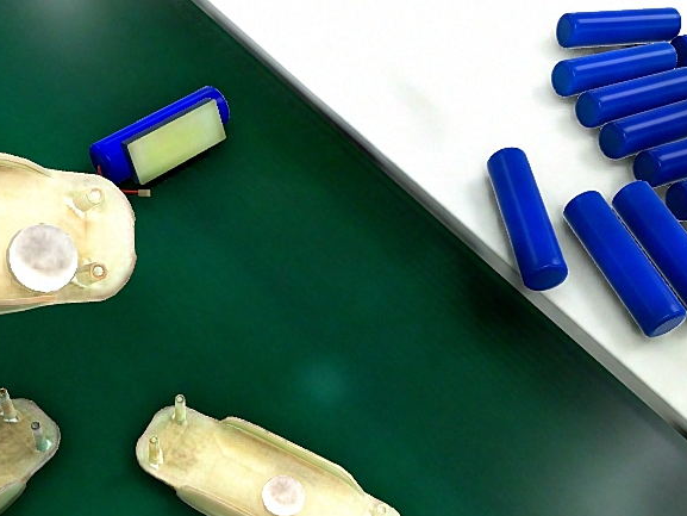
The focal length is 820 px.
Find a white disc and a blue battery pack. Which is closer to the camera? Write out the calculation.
White disc: pixel (41, 258), depth ~ 17.8 cm
Blue battery pack: pixel (198, 131), depth ~ 36.5 cm
Compare the depths: 17.8 < 36.5
Closer: white disc
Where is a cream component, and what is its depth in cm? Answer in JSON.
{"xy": [179, 447], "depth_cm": 29.2}
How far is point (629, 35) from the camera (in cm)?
44.4
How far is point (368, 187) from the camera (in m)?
0.383
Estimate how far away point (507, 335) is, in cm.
34.4
